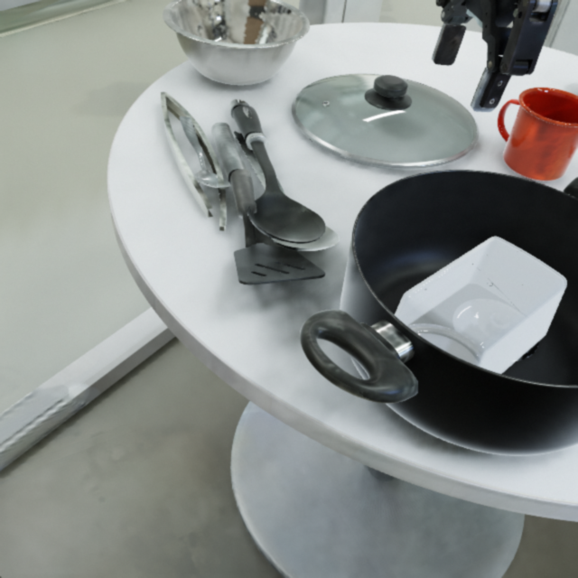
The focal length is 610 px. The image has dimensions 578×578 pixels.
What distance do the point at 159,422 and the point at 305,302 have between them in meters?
0.83

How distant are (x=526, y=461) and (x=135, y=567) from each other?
0.85m

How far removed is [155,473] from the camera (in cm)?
121.0

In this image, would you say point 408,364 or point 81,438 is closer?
point 408,364

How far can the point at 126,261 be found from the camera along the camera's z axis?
0.60 meters

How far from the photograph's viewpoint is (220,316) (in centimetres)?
53.9

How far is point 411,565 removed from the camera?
1103 mm

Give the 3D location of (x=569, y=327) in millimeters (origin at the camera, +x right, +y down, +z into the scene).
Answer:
(256, 35, 559)

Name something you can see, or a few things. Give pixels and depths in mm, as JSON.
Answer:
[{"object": "red mug", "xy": [548, 150], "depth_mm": 716}, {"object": "slotted turner", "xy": [289, 263], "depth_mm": 549}]

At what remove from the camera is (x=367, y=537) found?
113.0cm

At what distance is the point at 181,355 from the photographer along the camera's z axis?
1.43 meters

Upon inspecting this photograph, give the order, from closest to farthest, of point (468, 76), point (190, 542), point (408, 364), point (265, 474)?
point (408, 364), point (468, 76), point (190, 542), point (265, 474)

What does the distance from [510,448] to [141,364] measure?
109.3cm

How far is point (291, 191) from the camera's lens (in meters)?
0.69

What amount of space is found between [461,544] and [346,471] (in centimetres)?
24.9

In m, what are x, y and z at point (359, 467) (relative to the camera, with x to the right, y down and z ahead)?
(0.142, 0.358, 1.228)

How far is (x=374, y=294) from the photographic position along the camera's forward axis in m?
0.42

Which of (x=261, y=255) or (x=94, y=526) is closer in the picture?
(x=261, y=255)
